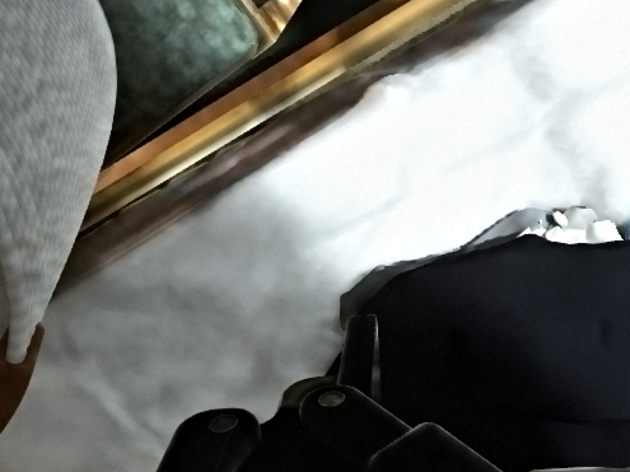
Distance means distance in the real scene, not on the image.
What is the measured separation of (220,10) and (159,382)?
423 mm

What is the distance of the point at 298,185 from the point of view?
0.655m

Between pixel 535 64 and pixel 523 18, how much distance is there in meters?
0.045

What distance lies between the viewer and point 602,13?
22.36 inches

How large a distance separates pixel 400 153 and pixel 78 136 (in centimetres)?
31.5

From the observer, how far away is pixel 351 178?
64.6 centimetres

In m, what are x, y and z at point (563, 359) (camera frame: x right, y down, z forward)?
(0.255, 0.127, 0.590)

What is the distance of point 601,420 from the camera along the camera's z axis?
1.994 feet

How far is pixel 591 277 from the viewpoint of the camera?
0.583 meters

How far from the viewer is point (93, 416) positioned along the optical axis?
0.783 m

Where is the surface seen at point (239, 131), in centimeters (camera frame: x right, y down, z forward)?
(-8.6, -12.9, 79.7)

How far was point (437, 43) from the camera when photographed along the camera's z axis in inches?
26.07

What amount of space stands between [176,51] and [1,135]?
1.054 feet

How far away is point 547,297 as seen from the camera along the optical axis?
588mm

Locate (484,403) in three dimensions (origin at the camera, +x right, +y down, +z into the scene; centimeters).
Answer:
(17.9, 17.6, 61.6)

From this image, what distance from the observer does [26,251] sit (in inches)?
12.82

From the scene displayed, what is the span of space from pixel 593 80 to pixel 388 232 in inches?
10.43

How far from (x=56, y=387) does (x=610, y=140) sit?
0.686m
